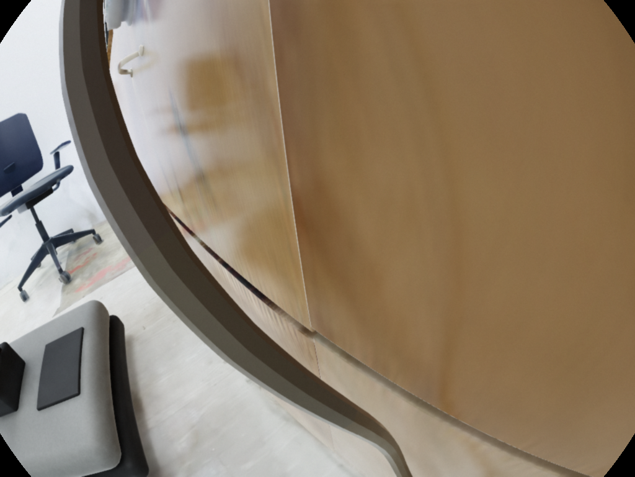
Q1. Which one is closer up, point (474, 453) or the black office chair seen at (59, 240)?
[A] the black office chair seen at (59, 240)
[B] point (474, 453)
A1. B

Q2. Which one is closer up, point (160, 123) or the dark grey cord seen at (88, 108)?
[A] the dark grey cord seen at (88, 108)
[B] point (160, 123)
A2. A

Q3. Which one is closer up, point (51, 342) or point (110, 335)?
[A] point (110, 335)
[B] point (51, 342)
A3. B

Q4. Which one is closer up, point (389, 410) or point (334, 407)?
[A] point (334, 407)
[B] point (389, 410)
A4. A

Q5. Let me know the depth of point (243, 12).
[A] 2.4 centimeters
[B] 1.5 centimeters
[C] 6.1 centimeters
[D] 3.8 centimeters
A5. C

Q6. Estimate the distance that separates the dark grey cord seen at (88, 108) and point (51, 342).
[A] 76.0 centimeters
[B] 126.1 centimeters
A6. A

